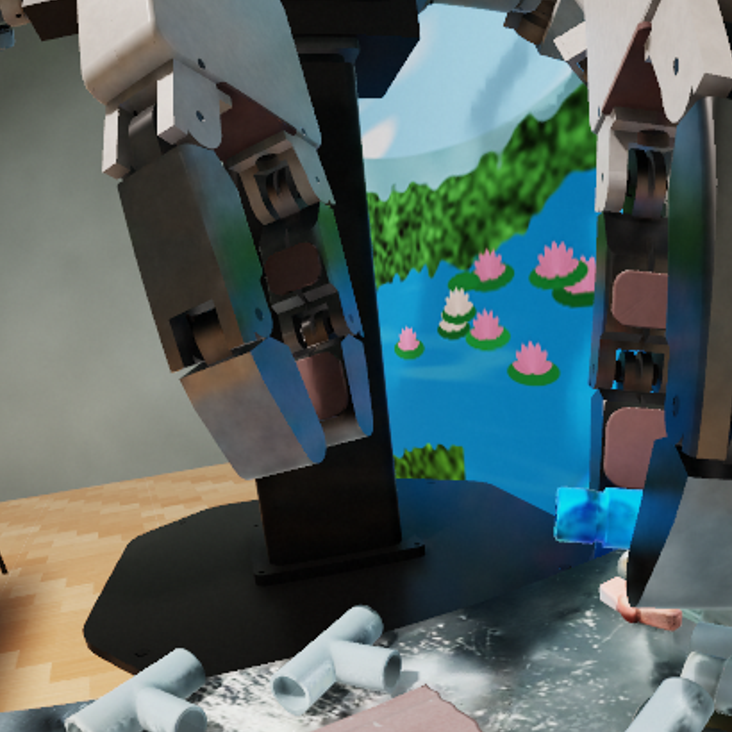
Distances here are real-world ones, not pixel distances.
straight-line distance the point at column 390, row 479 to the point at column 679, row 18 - 19.6 in
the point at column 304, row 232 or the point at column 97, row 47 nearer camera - the point at column 97, row 47
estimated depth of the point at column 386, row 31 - 21.0 in
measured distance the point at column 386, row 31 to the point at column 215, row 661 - 24.4 in
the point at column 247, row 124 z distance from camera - 9.8 in
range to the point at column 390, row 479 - 21.8 in
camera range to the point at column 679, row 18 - 3.9 in
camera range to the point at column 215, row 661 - 14.5 in
